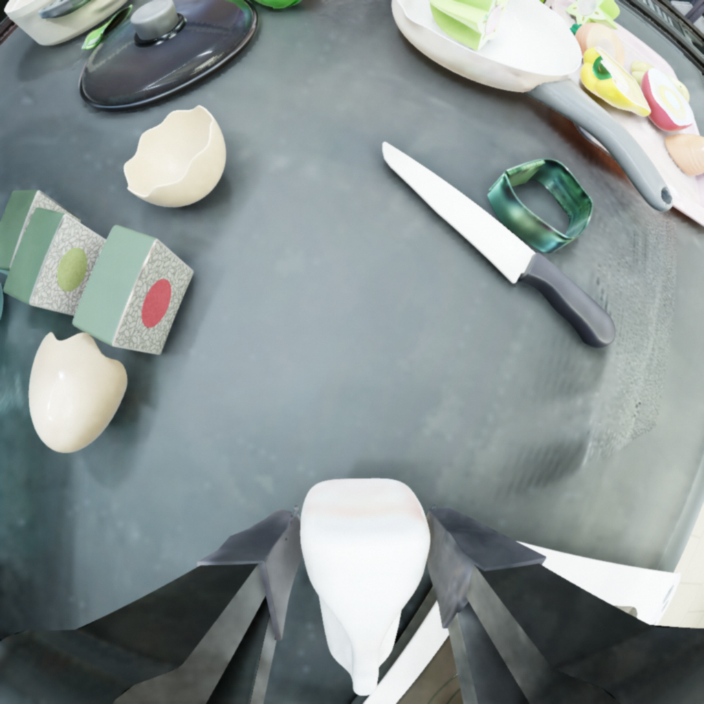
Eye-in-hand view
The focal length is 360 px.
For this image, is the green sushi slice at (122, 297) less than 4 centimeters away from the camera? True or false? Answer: false
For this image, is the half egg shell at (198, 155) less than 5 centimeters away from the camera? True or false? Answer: false
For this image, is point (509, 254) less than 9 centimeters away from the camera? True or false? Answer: false
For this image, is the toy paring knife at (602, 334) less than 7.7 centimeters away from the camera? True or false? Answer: false
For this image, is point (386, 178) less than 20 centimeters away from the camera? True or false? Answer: true
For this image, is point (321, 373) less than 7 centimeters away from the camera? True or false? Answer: false
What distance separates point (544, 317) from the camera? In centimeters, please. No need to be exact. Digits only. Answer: 14
